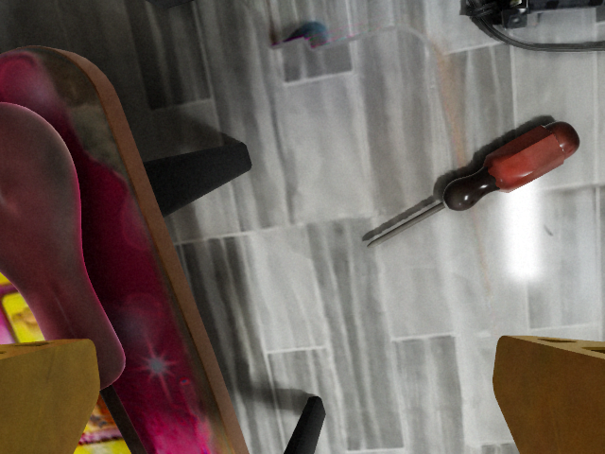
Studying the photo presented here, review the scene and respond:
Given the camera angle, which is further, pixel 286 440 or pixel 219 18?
pixel 286 440

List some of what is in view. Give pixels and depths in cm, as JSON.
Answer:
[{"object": "reddish-brown handled screwdriver", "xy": [520, 164], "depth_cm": 39.0}]

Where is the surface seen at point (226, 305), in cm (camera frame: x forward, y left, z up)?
(49.4, 8.1, -8.4)

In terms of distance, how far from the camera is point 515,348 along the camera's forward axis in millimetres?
96

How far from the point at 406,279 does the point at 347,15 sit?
253 mm

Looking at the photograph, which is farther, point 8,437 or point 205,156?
point 205,156

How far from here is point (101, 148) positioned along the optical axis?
14.8 centimetres

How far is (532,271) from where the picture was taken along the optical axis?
445mm

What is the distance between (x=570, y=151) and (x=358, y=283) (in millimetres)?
221

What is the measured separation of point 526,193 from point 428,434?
0.276 metres

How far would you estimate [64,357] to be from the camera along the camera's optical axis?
9.2cm

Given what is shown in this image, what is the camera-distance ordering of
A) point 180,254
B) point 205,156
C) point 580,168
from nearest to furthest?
point 205,156 < point 580,168 < point 180,254

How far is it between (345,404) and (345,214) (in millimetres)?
213

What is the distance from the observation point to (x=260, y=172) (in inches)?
17.84

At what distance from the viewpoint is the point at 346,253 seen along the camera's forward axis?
46.3 cm

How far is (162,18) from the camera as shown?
428mm

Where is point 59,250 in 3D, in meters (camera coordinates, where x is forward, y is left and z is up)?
(0.134, 0.070, -0.007)

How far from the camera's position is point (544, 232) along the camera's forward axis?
1.426 feet
